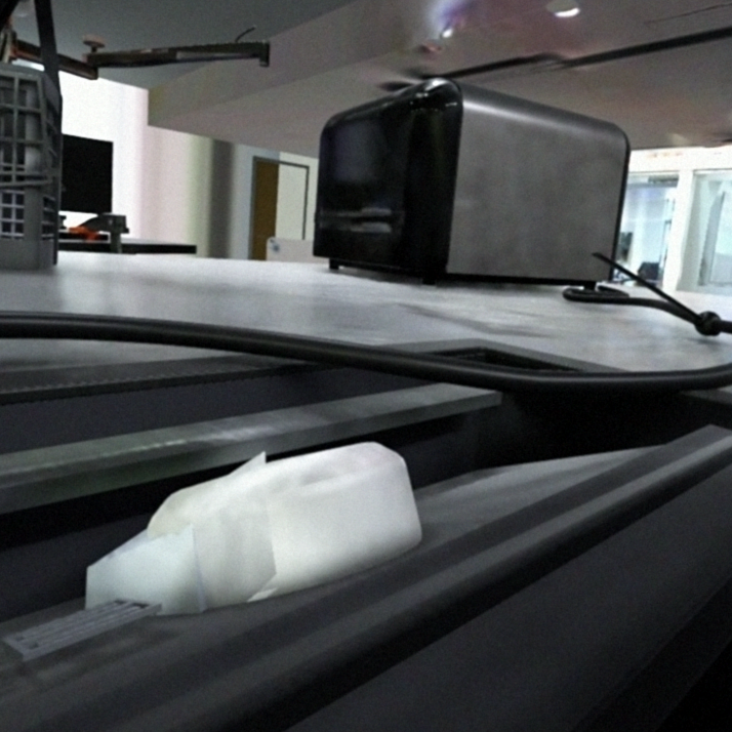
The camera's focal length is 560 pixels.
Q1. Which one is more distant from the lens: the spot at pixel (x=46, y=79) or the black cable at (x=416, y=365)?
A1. The spot at pixel (x=46, y=79).

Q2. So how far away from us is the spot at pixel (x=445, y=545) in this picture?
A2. 72 mm.

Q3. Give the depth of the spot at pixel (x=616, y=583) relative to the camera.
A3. 66 mm.

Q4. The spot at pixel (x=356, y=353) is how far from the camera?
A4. 125 mm.

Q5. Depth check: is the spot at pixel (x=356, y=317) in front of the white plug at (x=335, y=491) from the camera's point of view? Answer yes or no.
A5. No.

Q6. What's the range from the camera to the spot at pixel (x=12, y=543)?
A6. 103 mm.

